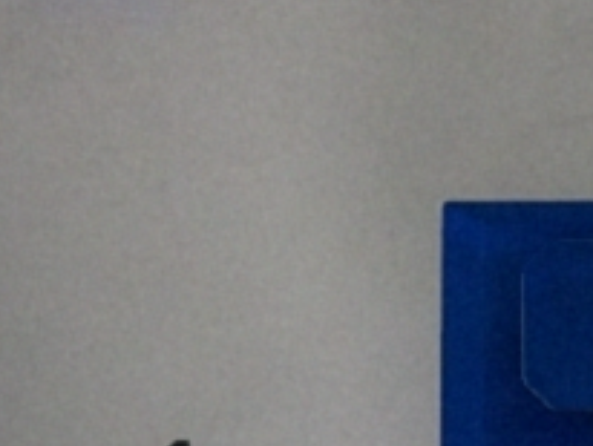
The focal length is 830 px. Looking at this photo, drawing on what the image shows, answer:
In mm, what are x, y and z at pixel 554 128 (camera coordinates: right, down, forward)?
(64, -24, 202)

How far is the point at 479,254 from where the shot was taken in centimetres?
12.3

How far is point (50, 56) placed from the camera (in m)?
0.235

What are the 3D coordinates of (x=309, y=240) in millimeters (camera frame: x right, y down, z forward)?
(4, 4, 208)

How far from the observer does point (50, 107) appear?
0.759ft

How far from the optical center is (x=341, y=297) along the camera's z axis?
0.203 meters

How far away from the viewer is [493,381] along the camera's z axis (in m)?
0.118

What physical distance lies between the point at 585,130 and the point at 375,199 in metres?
0.055

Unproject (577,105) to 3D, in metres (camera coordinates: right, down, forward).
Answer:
(0.070, -0.030, 0.202)

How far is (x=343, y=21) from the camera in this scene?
221mm

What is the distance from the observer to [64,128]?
0.751 feet

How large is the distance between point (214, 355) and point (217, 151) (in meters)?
0.051

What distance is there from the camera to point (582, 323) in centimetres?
10.4

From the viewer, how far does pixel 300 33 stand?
22.3 cm
